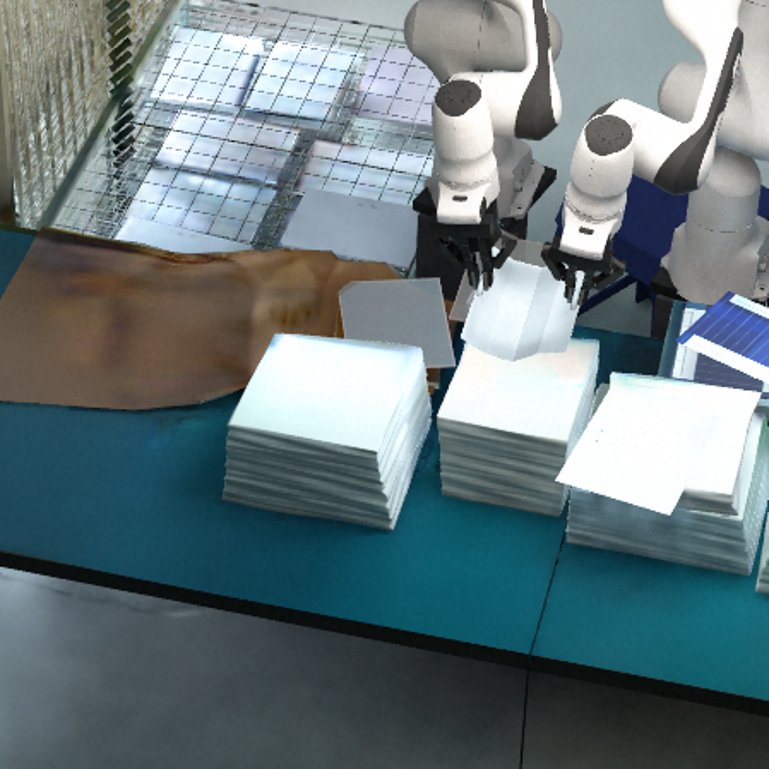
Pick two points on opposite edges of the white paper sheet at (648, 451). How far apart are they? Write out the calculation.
Actual size ≈ 17.3 cm
Edge pixels: (584, 432), (696, 466)
Apparent size = √((696 − 584)² + (466 − 432)²) = 117 px
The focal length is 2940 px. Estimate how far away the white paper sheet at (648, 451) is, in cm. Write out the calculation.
Distance = focal length × actual size / apparent size = 2940 × 17.3 / 117 = 434.7 cm
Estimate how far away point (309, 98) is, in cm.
557.0
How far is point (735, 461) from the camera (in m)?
4.265
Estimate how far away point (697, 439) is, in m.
4.302
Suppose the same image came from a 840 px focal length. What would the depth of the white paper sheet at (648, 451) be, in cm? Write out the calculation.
Distance = focal length × actual size / apparent size = 840 × 17.3 / 117 = 124.2 cm
